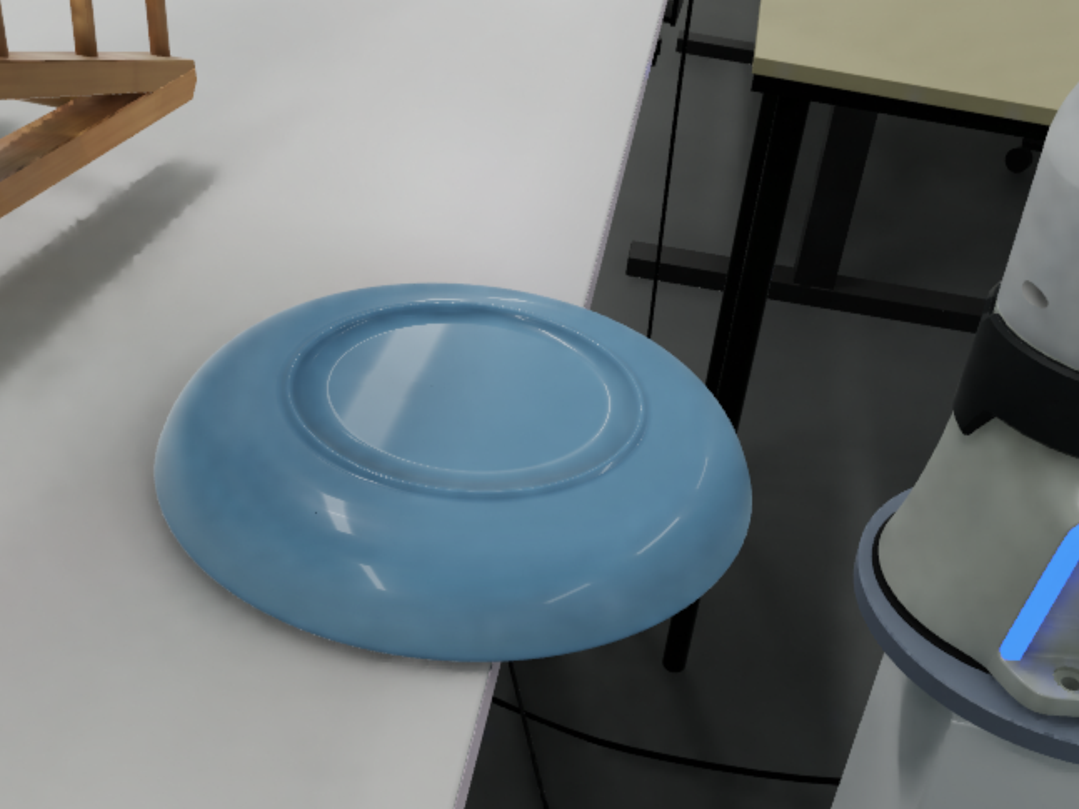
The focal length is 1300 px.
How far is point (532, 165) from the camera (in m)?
0.658
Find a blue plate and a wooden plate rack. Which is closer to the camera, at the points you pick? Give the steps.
Blue plate: at (522, 409), depth ≈ 42.2 cm
Wooden plate rack: at (89, 120), depth ≈ 52.3 cm
Depths: 42.2 < 52.3
Closer: blue plate
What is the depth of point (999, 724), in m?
0.559
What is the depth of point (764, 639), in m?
1.546
